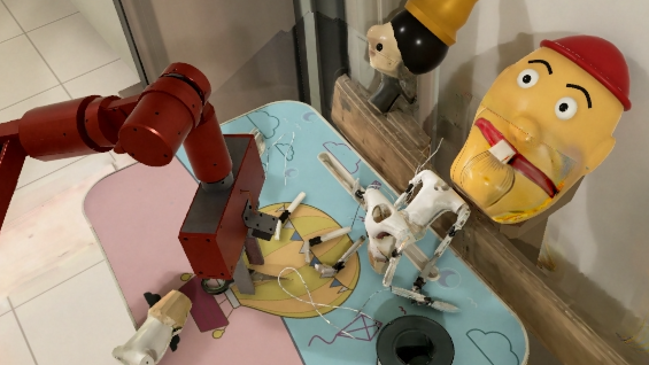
Which of point (339,199) and point (240,255) is at the front, depth-wise?
Answer: point (240,255)
Taking 300 cm as the threshold, is point (188,26) beyond it from the camera? (yes/no)
Answer: no
how far between point (240,255) and the yellow mask at (523,176)
(in centimeters)
Answer: 35.1
